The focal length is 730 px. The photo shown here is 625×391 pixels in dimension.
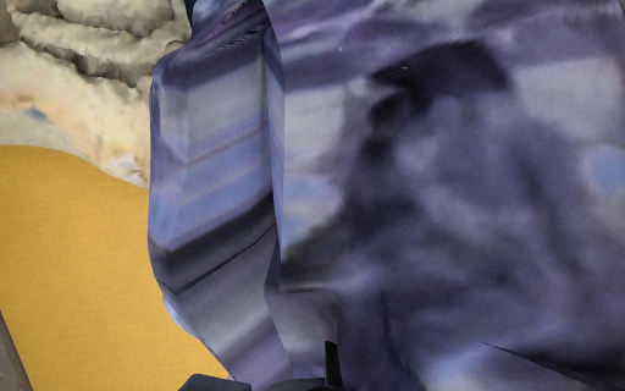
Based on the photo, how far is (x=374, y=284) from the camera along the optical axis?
13.2 centimetres

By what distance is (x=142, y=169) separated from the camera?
0.306 meters

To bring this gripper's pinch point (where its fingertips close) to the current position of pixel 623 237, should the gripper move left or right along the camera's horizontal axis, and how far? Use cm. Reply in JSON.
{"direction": "right", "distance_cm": 1.9}

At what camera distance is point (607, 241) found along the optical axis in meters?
0.120

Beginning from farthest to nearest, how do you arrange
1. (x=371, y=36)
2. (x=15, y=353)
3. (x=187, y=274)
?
(x=15, y=353) > (x=187, y=274) > (x=371, y=36)

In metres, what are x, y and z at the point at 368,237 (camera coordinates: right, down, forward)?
(0.010, 0.008, 0.131)

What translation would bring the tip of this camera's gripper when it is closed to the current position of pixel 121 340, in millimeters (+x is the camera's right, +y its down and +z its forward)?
(-143, 48, 260)

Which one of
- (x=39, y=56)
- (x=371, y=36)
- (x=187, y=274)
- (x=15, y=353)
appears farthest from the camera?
(x=15, y=353)

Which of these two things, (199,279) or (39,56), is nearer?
(199,279)

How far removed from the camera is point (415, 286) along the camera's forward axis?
130 mm

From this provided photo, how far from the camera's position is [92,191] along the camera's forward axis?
0.385 m

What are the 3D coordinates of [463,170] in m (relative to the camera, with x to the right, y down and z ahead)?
(0.026, -0.004, 0.127)

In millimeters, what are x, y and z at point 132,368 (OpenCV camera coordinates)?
(-107, 103, 438)

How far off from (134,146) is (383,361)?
0.644ft

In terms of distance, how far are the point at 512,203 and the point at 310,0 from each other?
0.160 feet

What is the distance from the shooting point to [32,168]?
0.380 m

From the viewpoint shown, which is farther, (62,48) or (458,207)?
(62,48)

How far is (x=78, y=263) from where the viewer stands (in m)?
0.405

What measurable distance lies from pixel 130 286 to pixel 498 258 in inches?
12.54

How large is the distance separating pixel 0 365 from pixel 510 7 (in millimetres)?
396

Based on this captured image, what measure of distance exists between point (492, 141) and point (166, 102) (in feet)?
0.196

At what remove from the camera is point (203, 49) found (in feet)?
0.426

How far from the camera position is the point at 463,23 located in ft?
0.375

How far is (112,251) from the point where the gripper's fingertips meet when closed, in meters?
0.272

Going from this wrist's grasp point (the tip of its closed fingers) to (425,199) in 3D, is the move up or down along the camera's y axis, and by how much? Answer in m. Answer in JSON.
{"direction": "up", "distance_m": 0.035}

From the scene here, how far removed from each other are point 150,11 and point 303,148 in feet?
0.561
